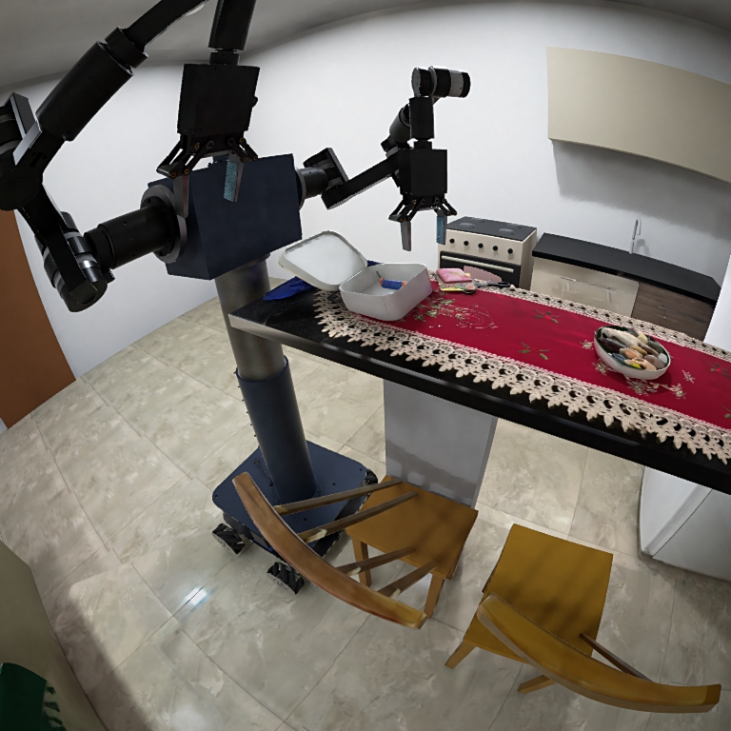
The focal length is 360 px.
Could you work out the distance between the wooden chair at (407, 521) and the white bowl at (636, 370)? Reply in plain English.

74.5cm or so.

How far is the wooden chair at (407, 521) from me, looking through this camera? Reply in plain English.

Somewhere near 97.3cm.

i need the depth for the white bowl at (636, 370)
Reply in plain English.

About 44.1cm.

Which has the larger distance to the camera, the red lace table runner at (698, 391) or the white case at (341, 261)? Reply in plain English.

The white case.

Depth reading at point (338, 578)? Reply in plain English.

Close to 41.2cm.

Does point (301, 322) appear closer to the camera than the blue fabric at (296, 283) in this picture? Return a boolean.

True

